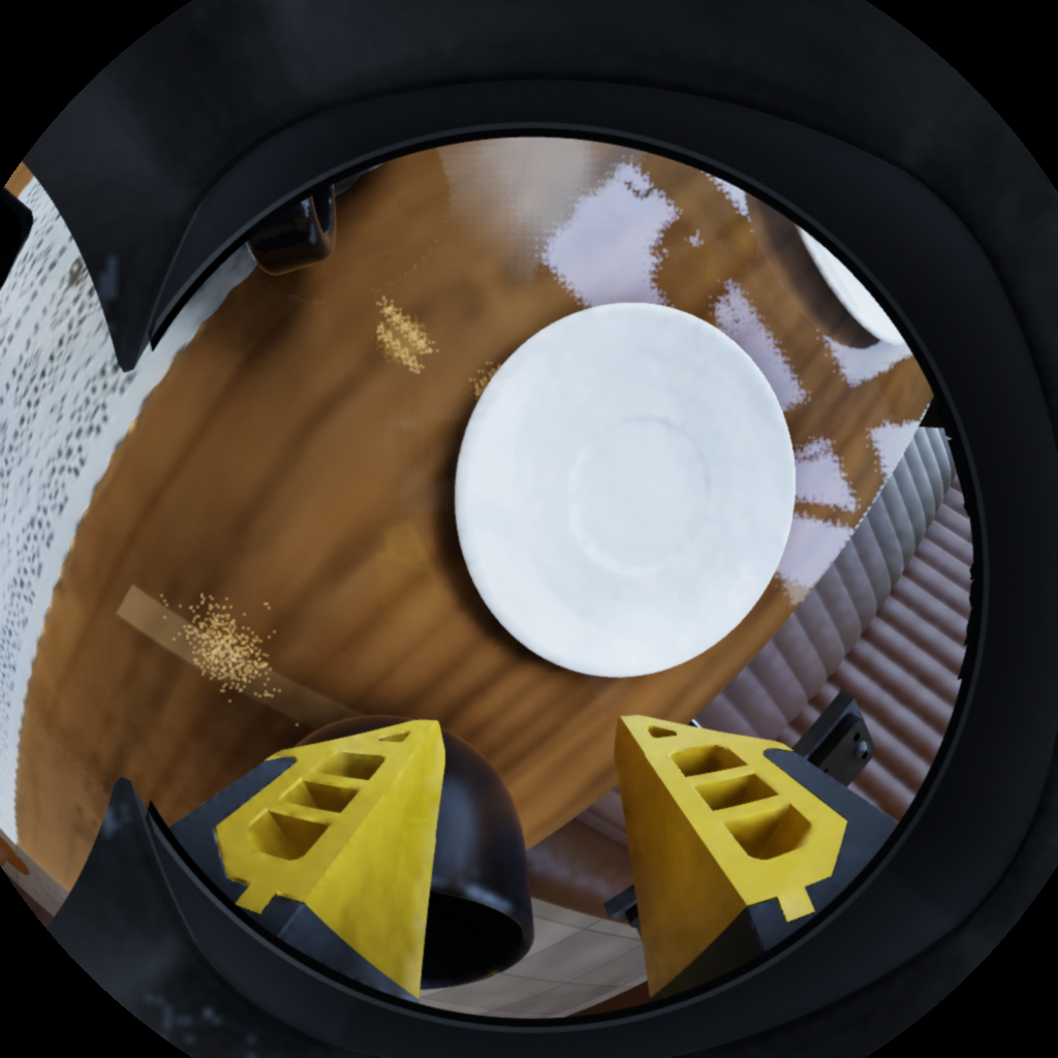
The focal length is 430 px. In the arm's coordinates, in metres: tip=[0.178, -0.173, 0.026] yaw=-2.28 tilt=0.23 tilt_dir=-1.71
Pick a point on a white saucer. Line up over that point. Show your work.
White saucer: pixel (644, 532)
Going straight down, the gripper lands at: (493, 631)
Error right in the image ≈ 0.054 m
Error up in the image ≈ 0.032 m
Image right, in the arm's axes = (cos(yaw), sin(yaw)) = (cos(-2.28), sin(-2.28)) = (-0.651, -0.759)
Image up, in the arm's axes = (-sin(yaw), cos(yaw)) = (0.759, -0.651)
Move = error right × image right + error up × image up = 0.054 × (-0.651, -0.759) + 0.032 × (0.759, -0.651) = (-0.011, -0.062) m
New position = tip + move = (0.178, -0.173) + (-0.011, -0.062) = (0.167, -0.235) m
Length of the move = √((-0.011)² + (-0.062)²) = 0.063 m
Lined up already (within 0.02 m)? 0.063 ≥ 0.02, so no
